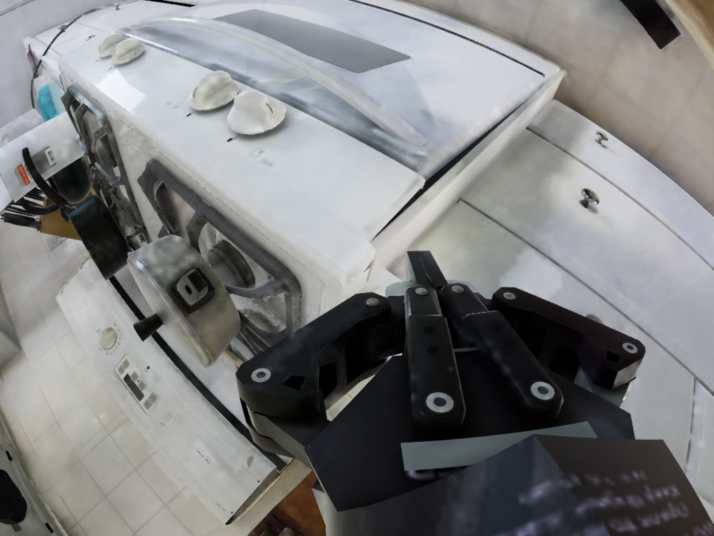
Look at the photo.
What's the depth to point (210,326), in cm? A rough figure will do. 34 cm
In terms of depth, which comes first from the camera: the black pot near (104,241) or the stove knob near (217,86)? the stove knob
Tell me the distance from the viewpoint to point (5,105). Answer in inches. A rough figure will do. 32 in
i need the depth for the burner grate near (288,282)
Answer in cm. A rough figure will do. 30 cm
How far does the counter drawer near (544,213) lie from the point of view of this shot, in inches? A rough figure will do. 16 in
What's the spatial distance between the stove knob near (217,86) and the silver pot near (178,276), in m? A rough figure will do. 0.20 m
